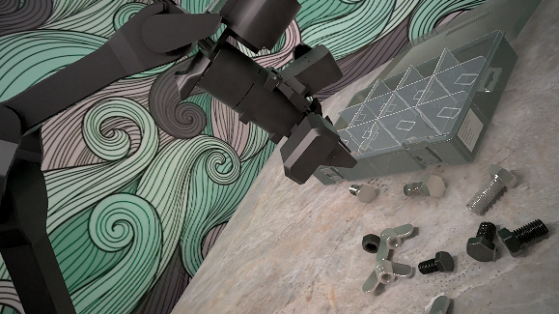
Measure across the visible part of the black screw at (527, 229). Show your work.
Physical span ≈ 3.5 cm
Endpoints: (504, 246), (541, 221)
Span in the image = √((541 − 504)² + (246 − 221)²) = 45 px
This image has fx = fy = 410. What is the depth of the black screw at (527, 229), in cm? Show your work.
Distance from the camera = focal length × physical span / span in the image = 410 × 3.5 / 45 = 31.9 cm
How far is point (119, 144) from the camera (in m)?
0.938
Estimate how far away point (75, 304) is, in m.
0.784
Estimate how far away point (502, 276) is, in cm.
33.4
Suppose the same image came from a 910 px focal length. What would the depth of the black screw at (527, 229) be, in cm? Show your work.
Distance from the camera = focal length × physical span / span in the image = 910 × 3.5 / 45 = 70.8 cm
